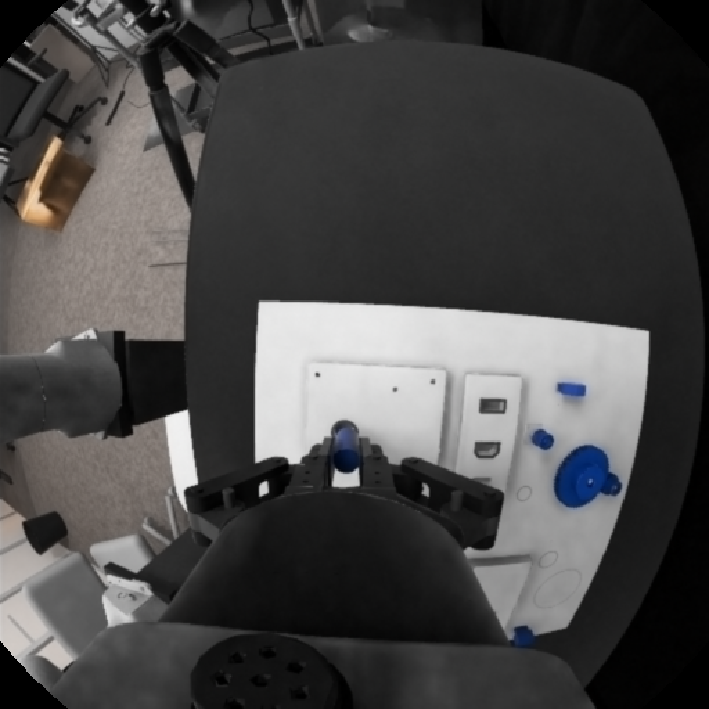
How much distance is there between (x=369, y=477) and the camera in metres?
0.120

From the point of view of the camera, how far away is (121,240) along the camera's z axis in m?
1.249

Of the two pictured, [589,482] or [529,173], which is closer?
[589,482]

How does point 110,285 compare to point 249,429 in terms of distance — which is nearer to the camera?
point 249,429

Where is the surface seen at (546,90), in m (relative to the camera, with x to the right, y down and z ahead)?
(0.225, -0.309, 0.225)

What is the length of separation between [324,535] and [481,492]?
0.281ft

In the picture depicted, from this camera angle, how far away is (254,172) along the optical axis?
263 millimetres

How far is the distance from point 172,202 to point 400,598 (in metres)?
1.653

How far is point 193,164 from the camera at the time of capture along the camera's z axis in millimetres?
1194

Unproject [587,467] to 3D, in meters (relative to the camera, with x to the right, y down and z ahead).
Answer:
(0.207, 0.100, 0.212)

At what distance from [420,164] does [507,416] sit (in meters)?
0.233

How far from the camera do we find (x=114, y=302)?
49.55 inches

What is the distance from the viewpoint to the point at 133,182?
4.065ft

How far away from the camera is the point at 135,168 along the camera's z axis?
1238 millimetres

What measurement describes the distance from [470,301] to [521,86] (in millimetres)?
279

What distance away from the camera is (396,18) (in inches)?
26.88

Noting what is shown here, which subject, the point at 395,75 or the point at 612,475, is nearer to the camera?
the point at 612,475
